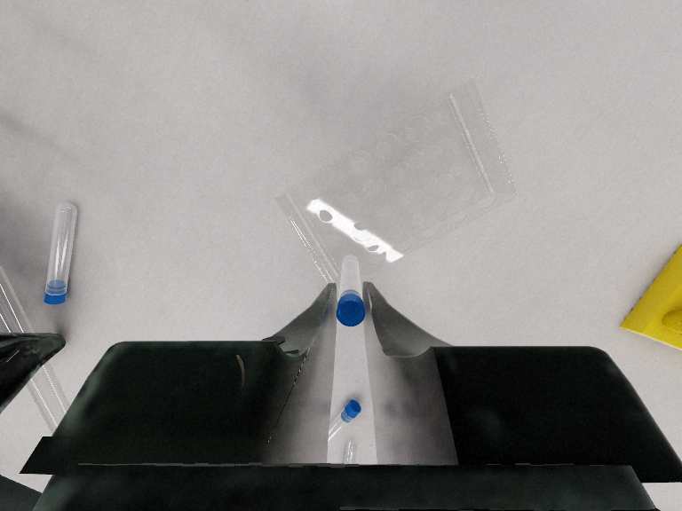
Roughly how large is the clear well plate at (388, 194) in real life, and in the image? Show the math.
True size ≈ 13.2 cm
Edges: (306, 251), (498, 134)
Size in the image = sqrt((498 - 306)^2 + (251 - 134)^2) = 225 px
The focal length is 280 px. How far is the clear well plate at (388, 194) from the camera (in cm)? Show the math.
Depth = focal length * true size / size in the image = 280 * 13.2 / 225 = 16.4 cm
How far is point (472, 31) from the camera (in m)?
0.174
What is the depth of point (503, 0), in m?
0.169
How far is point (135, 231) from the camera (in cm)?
21.7
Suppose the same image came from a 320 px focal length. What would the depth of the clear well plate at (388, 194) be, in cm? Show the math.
Depth = focal length * true size / size in the image = 320 * 13.2 / 225 = 18.8 cm
